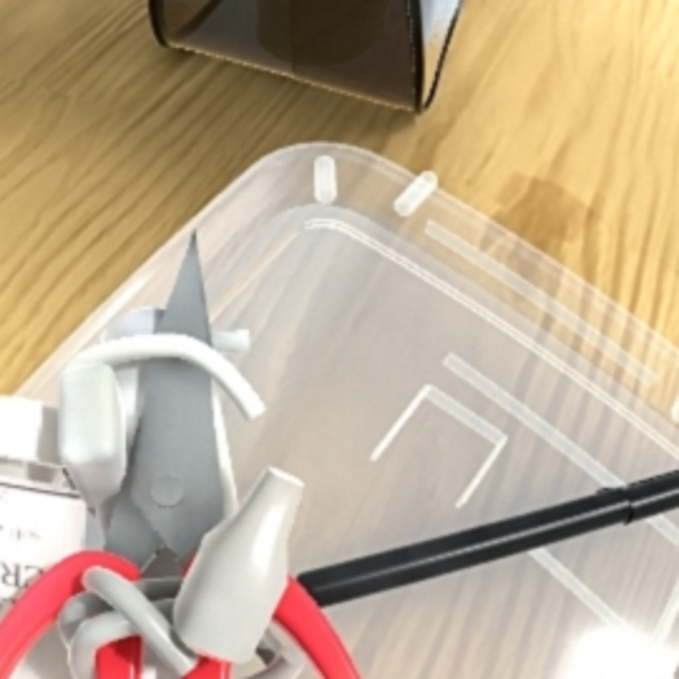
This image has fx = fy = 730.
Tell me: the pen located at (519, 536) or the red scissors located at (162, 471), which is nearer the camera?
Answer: Comparing the pen located at (519, 536) with the red scissors located at (162, 471), the nearer to the camera is the red scissors.
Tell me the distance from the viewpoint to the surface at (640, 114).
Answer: From the viewpoint of this photo, the surface at (640, 114) is 31.5 cm away.
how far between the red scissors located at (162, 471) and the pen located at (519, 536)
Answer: The red scissors located at (162, 471) and the pen located at (519, 536) are 9.3 cm apart.
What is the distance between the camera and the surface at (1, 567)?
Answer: From where the picture was taken, the surface at (1, 567) is about 13.6 cm away.
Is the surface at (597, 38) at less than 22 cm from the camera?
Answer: no
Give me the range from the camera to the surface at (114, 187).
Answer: The camera depth at the surface at (114, 187) is 24.3 cm.
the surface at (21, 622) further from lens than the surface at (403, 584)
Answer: no
